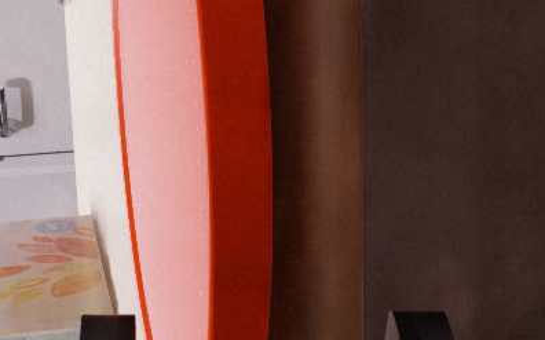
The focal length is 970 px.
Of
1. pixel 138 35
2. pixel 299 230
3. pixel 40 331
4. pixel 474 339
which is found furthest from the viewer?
pixel 40 331

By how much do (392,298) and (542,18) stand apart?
2.36 inches

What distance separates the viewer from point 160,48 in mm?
189

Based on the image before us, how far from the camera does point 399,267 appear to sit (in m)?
0.192

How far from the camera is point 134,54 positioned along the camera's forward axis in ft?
0.784

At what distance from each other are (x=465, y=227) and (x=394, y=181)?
0.018 metres

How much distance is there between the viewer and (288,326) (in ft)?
0.572

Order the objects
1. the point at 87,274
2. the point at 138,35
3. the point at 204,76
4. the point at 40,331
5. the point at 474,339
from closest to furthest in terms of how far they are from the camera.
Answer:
1. the point at 204,76
2. the point at 474,339
3. the point at 138,35
4. the point at 40,331
5. the point at 87,274

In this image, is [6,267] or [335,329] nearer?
[335,329]

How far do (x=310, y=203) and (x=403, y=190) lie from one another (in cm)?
2.8

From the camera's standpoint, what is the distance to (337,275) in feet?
0.560

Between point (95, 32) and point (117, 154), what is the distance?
0.377 feet

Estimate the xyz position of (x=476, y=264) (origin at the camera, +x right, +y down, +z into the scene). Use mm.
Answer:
(40, 19, 195)

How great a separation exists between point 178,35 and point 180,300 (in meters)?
0.053

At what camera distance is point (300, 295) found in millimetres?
172

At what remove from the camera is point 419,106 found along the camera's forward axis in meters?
0.186

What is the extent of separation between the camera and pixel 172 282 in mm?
198

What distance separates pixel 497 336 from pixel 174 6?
0.305 feet

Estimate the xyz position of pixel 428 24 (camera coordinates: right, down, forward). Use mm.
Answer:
(29, -27, 183)

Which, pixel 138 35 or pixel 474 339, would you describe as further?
pixel 138 35

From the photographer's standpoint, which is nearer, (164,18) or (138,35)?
(164,18)

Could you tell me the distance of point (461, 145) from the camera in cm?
18.9

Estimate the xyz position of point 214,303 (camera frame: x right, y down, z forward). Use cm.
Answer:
(-0.9, 2.0, 14.6)
